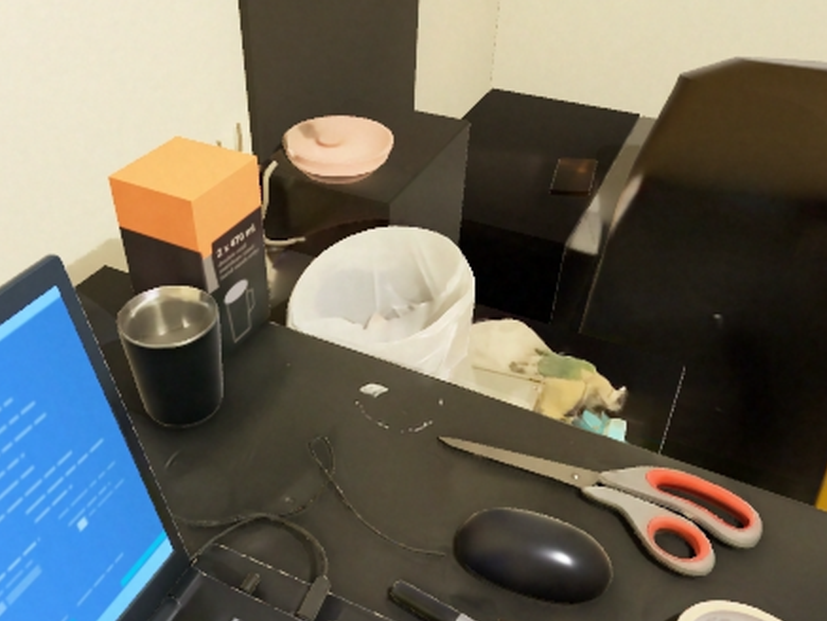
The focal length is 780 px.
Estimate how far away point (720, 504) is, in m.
0.568
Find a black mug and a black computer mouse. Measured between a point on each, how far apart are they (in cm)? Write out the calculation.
Black mug: pixel (159, 351), depth ≈ 58.1 cm
Black computer mouse: pixel (528, 567), depth ≈ 50.7 cm
Offset in the image plane ≈ 29.2 cm
Depth offset = 58.1 - 50.7 = 7.4 cm
Total distance = √(offset in the image plane² + depth offset²) = √(29.2² + 7.4²) = 30.1 cm
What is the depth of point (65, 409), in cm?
39.1
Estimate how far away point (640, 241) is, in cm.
129.9
